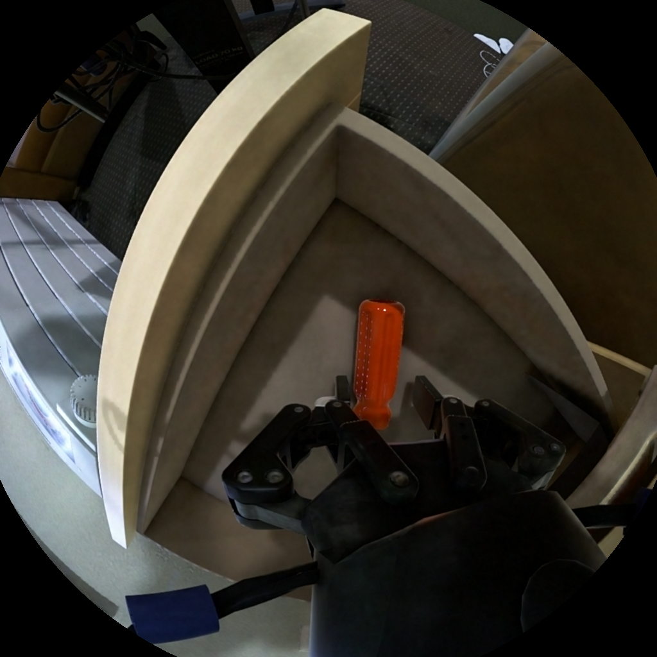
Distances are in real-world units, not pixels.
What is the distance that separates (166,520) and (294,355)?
218 mm

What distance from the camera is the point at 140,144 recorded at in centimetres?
57.3

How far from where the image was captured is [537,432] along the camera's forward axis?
7.8cm

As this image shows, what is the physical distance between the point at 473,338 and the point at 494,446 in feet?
0.299

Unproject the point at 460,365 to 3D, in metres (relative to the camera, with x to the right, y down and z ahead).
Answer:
(0.104, 0.029, 0.177)

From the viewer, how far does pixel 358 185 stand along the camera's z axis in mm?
108

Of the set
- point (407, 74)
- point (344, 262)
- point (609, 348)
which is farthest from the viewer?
point (407, 74)

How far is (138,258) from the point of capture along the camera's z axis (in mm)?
52

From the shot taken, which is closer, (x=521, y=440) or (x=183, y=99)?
(x=521, y=440)

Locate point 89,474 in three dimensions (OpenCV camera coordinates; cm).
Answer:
(-31.1, 19.0, 17.5)

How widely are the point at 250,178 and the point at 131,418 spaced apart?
9.3 centimetres

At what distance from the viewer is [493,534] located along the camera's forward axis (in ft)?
0.082

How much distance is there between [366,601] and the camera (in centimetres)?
2.3

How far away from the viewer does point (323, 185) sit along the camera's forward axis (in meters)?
0.103

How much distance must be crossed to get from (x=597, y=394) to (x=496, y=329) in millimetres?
99

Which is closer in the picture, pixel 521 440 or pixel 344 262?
pixel 521 440

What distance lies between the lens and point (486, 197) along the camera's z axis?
0.202 m
